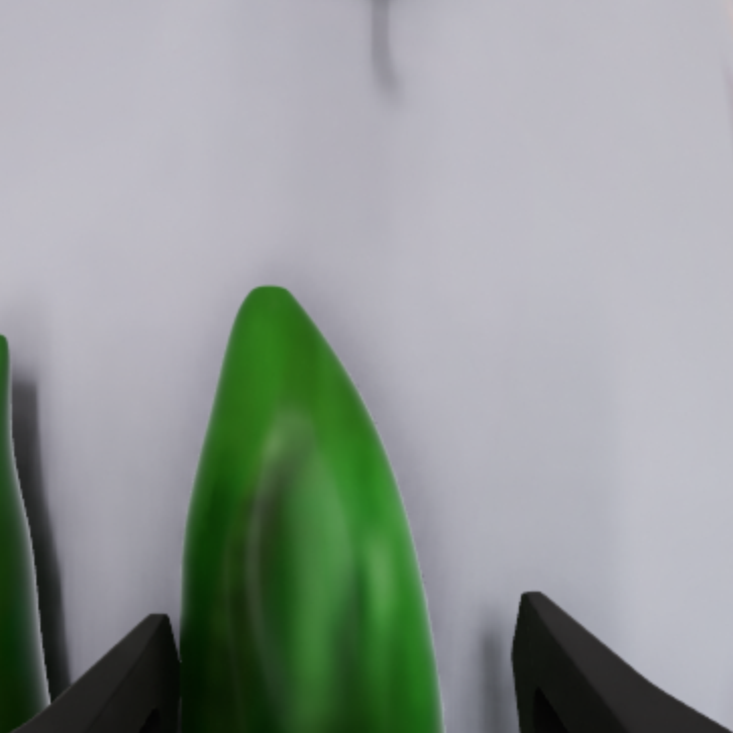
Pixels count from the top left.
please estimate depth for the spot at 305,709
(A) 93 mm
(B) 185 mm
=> A
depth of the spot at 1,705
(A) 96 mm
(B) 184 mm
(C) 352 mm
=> A
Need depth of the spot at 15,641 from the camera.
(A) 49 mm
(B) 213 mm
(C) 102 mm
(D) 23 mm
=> C
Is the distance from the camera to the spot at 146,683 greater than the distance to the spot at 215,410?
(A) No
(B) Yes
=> A
